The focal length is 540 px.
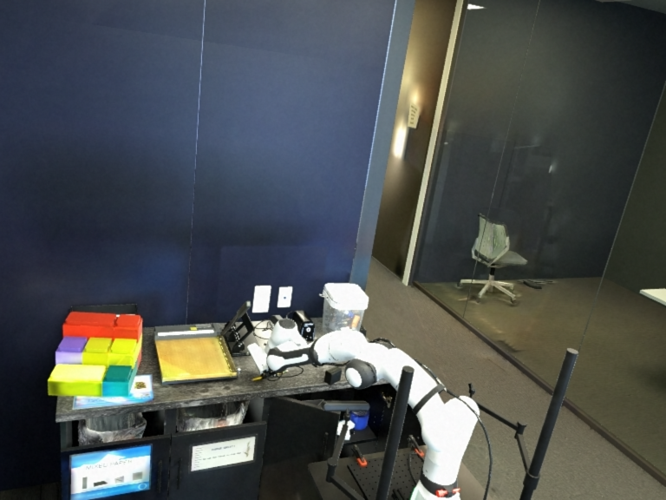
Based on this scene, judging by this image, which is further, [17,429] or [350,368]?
[17,429]

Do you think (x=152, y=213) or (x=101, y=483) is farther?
(x=152, y=213)

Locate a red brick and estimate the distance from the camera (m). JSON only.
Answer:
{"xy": [124, 330], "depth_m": 2.218}

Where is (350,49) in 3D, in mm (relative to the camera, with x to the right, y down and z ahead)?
(83, -932, 2541)

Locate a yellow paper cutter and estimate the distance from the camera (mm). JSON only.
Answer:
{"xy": [204, 353], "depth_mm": 2388}

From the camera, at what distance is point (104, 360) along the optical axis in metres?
2.15

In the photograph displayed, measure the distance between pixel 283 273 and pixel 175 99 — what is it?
39.29 inches

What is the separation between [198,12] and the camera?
224.0 cm

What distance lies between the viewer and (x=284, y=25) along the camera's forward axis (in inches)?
94.07

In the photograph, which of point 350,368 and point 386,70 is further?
point 386,70

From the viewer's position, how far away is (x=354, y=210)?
112.26 inches

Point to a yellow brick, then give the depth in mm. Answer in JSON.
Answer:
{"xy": [88, 383], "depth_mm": 2062}

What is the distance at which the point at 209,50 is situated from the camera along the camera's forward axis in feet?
7.57

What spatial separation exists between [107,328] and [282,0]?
5.127 feet

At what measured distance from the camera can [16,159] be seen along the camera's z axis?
2.17 metres

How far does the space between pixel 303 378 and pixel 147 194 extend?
42.20 inches

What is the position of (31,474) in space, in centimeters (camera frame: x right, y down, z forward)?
(-148.2, 110.2, 267.9)

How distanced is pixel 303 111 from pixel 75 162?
1022 mm

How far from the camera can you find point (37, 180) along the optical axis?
2231mm

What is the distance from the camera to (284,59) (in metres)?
2.44
